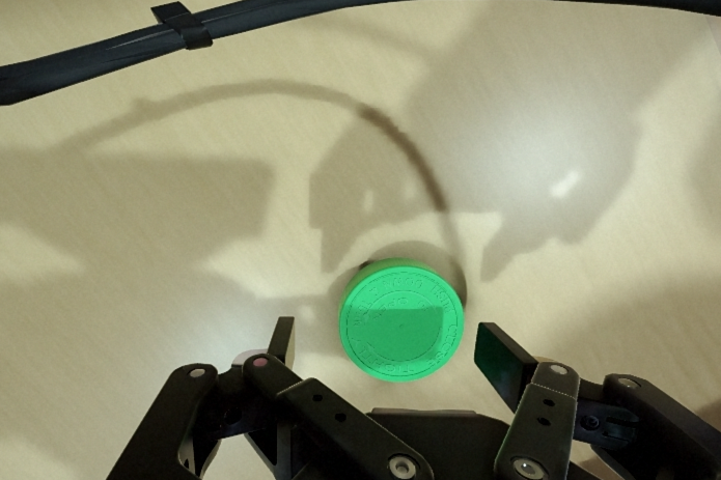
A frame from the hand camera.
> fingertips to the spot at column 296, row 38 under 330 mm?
Yes
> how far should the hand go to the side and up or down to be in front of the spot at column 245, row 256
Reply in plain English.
Roughly 75 mm left and 29 mm up.
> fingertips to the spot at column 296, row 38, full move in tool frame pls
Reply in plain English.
In the gripper frame, the offset from the fingertips to the spot at column 296, row 38 is 43 mm left, 144 mm up and 33 mm forward.
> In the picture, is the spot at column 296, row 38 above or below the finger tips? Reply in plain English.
In the picture, the spot at column 296, row 38 is above the finger tips.
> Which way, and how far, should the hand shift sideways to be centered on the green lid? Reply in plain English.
I'd say 24 mm right.
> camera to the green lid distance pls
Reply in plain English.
Depth: 179 mm.
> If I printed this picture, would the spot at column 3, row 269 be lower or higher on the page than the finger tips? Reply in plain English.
In the picture, the spot at column 3, row 269 appears higher than the finger tips.
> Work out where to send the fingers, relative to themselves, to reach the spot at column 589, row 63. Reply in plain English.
Head 109 mm right, 132 mm up and 29 mm forward.
